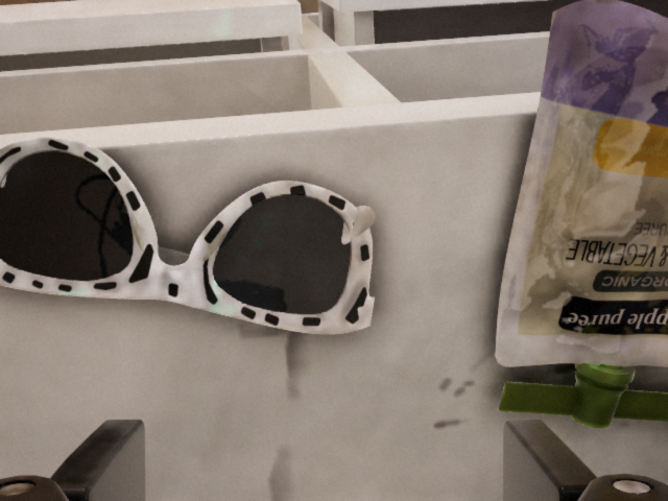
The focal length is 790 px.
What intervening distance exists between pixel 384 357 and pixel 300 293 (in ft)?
0.146

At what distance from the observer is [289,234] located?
0.231 m

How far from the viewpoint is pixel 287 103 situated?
424mm

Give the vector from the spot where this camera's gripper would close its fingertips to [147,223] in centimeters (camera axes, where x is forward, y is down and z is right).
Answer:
(6.3, -4.9, -5.0)

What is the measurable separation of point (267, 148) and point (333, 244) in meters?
0.034

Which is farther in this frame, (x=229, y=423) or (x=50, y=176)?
(x=229, y=423)

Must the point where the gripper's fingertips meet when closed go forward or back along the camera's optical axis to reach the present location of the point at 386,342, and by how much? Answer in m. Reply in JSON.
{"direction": "forward", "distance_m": 0.101}

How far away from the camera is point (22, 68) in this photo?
662mm

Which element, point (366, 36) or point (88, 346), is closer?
point (88, 346)

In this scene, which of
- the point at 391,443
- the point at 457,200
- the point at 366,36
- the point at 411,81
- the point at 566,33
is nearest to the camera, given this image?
the point at 566,33

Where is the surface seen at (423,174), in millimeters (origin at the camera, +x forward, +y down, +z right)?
(241, -23, 27)

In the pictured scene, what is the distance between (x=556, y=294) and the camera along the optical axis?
0.247 m

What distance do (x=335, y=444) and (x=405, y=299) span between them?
57 mm

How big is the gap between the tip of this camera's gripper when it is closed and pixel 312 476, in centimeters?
12.2

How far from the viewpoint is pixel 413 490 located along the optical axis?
0.280m

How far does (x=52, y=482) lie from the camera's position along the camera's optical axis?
10.7 cm

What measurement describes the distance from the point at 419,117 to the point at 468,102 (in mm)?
26

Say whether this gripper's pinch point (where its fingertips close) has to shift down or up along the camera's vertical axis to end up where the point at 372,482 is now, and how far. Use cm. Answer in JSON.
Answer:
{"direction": "down", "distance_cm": 4.0}

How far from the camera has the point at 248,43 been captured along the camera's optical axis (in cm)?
67.3

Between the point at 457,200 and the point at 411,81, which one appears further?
the point at 411,81

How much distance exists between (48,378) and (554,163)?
0.555ft

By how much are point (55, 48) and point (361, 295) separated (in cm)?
28.3

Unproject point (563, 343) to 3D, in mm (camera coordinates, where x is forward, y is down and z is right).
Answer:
(256, 30, 74)

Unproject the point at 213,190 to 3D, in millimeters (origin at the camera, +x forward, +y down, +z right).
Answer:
(235, -18, -36)

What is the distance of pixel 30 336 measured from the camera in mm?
245

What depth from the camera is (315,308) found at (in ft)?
0.770

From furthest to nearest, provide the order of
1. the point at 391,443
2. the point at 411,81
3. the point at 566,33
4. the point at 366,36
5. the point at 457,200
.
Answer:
the point at 366,36
the point at 411,81
the point at 391,443
the point at 457,200
the point at 566,33
